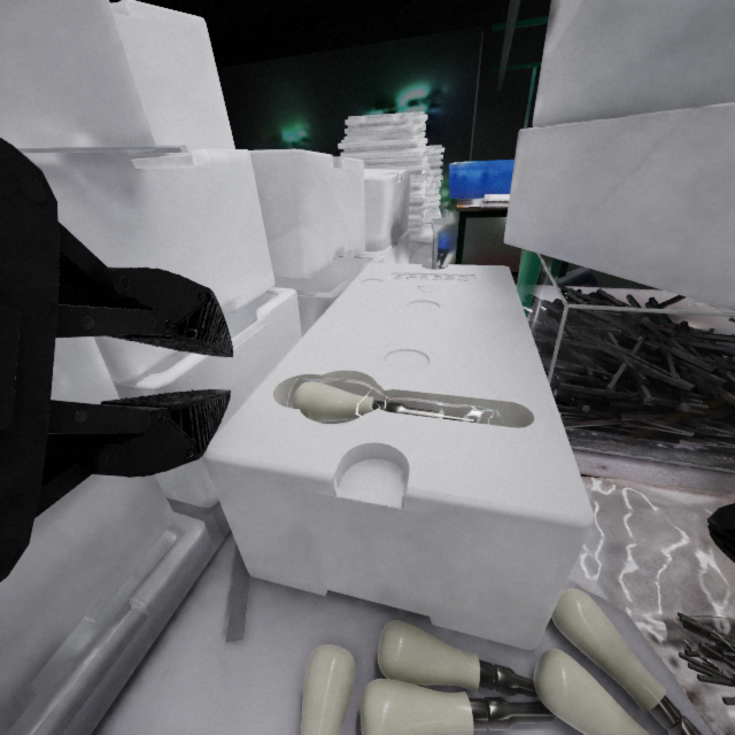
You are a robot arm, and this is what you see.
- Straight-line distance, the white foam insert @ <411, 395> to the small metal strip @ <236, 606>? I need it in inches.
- 6.2 inches
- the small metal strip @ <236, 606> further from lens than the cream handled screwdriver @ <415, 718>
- Yes
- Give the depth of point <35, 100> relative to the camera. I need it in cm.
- 12.5 centimeters
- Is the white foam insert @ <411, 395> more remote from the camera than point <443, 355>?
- No
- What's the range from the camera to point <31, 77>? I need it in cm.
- 12.3 centimeters
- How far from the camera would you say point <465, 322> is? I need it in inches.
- 10.3 inches
